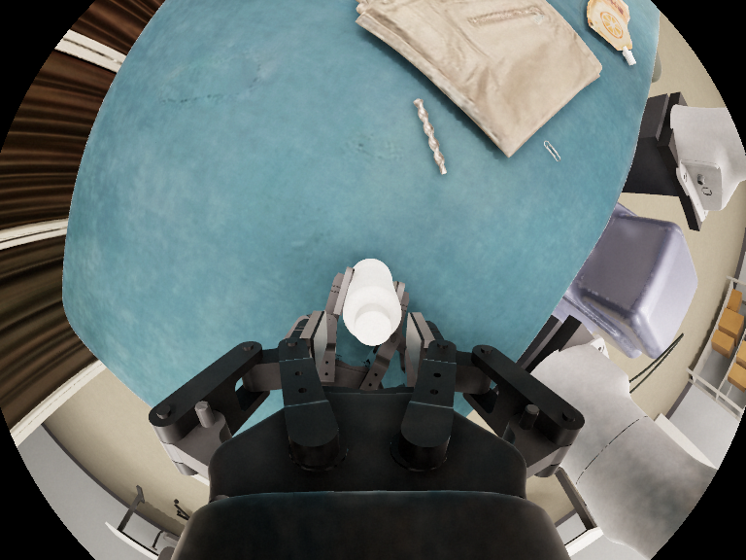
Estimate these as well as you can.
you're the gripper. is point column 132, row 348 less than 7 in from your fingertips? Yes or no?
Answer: no
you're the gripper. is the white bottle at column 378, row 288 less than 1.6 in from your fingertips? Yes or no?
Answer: yes
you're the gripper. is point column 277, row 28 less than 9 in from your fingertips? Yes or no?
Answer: no
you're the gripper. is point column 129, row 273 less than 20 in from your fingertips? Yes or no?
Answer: yes
